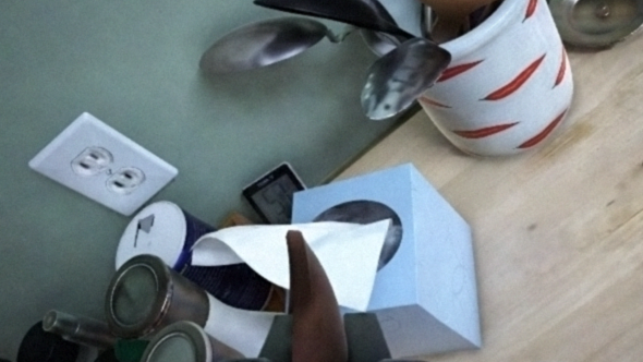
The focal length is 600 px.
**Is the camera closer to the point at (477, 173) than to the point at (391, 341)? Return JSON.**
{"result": false}

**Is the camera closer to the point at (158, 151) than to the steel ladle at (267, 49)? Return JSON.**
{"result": false}

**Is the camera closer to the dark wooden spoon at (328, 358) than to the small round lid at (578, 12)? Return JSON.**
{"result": true}

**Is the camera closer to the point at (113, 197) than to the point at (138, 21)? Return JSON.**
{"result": false}

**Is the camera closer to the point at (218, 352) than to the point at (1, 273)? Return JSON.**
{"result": true}

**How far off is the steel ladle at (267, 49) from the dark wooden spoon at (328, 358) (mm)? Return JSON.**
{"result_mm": 379}

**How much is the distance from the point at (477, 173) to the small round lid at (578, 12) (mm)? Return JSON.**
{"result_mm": 192}

